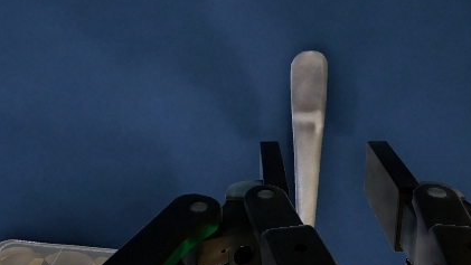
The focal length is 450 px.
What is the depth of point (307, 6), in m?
0.164
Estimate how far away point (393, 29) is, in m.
0.168
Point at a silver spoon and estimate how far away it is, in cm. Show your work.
Pixel: (308, 125)
Opposite edges: (293, 138), (322, 138)
Size in pixels = 322 - 293 = 29 px
Real size ≈ 1.1 cm
Depth = focal length · real size / size in pixels = 450 · 1.1 / 29 = 17.1 cm
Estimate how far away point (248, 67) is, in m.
0.172
